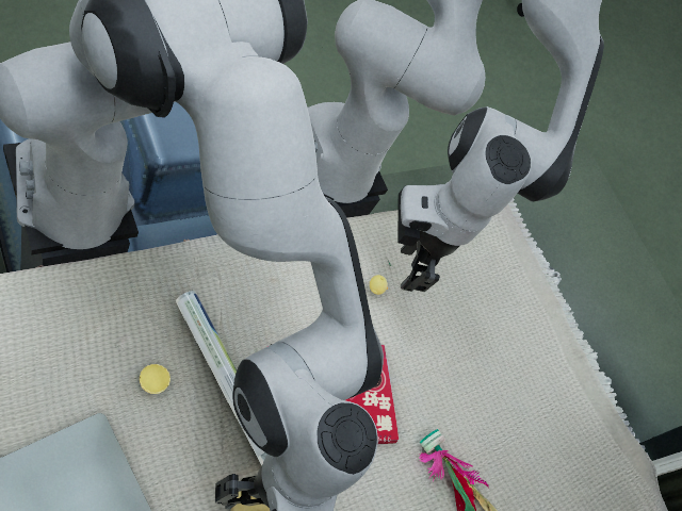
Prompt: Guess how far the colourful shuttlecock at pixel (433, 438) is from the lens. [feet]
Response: It's about 4.2 ft away.

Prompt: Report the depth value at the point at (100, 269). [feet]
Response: About 4.1 ft from the camera.

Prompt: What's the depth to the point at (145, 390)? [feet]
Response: Around 3.8 ft.

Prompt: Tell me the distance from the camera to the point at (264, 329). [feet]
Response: Depth: 4.3 ft.

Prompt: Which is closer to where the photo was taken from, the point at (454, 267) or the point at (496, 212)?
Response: The point at (496, 212) is in front.

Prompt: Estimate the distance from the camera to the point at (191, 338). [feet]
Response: About 4.1 ft from the camera.

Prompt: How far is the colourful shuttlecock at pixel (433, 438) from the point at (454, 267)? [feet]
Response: Around 1.2 ft.

